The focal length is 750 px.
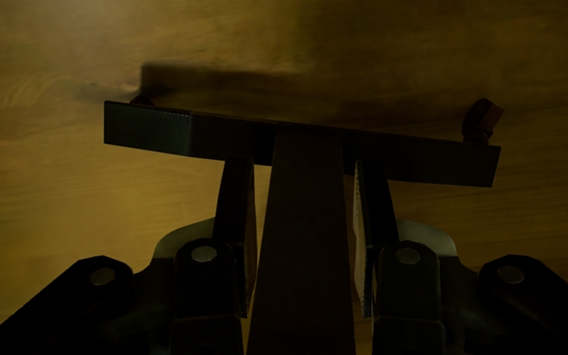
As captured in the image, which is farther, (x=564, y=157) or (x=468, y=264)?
(x=468, y=264)

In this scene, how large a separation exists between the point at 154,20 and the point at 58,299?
3.731ft

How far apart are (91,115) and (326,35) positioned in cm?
42.8

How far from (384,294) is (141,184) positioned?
4.101ft

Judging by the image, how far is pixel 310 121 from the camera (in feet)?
4.247

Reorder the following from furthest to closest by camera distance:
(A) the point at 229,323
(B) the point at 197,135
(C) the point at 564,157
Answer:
(C) the point at 564,157 → (B) the point at 197,135 → (A) the point at 229,323

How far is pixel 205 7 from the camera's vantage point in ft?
3.979

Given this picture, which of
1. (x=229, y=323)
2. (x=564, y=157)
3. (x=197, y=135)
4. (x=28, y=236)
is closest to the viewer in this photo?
(x=229, y=323)

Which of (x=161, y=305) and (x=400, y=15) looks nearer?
(x=161, y=305)

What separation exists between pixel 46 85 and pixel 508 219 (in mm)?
855

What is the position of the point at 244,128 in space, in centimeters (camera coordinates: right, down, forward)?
(-6.1, -7.5, 114.7)

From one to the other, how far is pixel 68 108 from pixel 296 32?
0.415 meters

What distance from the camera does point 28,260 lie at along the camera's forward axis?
143.0 centimetres

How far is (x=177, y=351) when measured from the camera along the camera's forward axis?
119 mm

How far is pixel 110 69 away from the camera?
126.2 centimetres

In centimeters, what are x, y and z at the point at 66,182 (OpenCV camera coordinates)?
(-39.1, 1.0, 135.7)

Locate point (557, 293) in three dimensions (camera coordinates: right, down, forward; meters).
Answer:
(0.050, 0.021, 0.135)

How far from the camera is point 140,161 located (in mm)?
1335

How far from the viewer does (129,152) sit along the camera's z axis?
1328mm

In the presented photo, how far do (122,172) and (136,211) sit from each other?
3.17 inches

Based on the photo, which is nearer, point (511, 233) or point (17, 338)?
point (17, 338)

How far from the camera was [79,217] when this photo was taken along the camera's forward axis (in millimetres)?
1388

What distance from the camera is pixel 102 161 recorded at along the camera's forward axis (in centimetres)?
133.7
